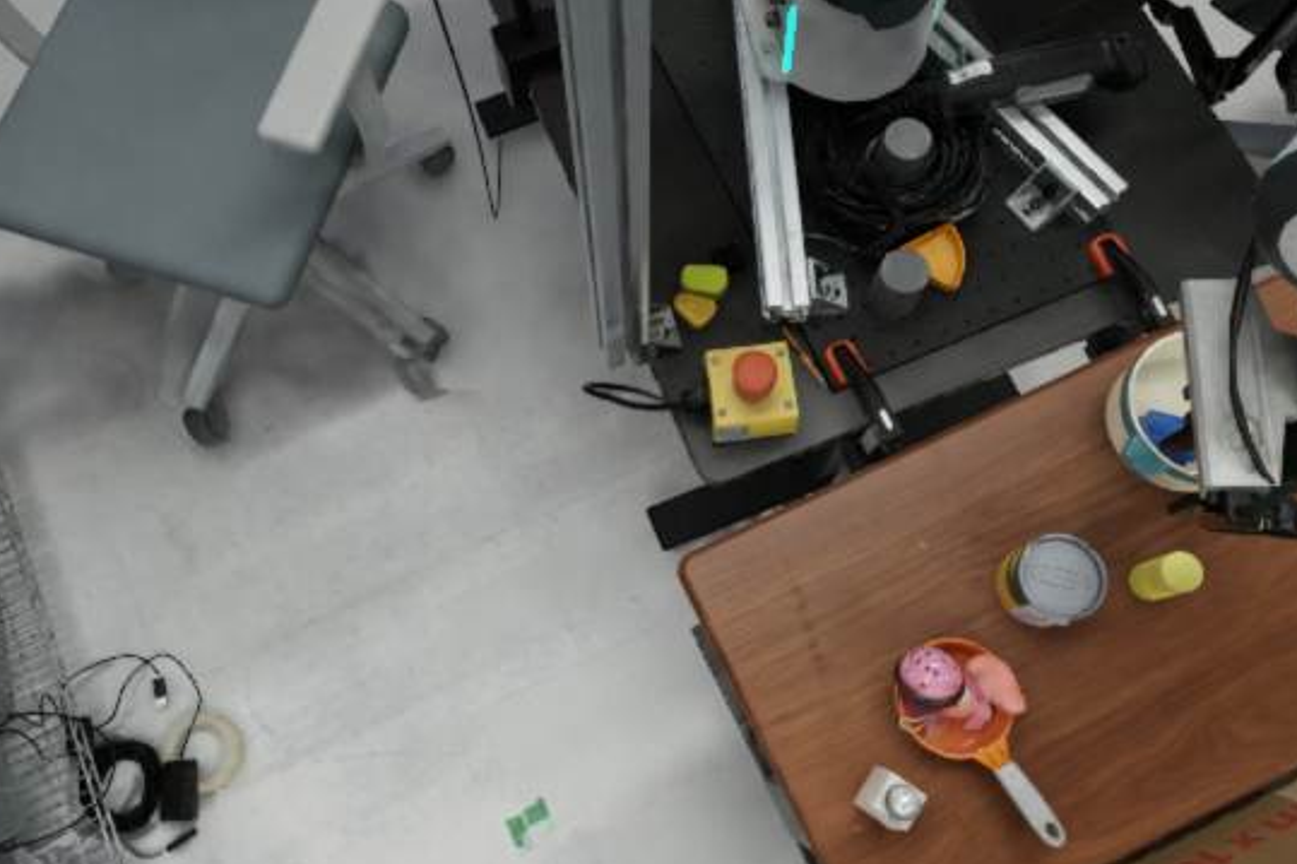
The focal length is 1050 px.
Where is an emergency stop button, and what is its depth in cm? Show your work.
Position in the image: (761, 379)
Edge pixels: (681, 404), (793, 388)
Size in the image = √((793 − 681)² + (404 − 388)²) = 113 px
True size ≈ 10.0 cm
Depth = focal length × true size ÷ size in the image = 1050 × 10.0 ÷ 113 = 92.9 cm
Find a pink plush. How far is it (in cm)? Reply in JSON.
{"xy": [1002, 687], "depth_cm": 78.8}
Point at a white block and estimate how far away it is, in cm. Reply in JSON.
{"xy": [898, 800], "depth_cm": 73.9}
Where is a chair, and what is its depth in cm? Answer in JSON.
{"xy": [191, 78], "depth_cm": 137.3}
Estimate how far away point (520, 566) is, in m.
1.641
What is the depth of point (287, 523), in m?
1.687
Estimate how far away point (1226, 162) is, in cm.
99.8
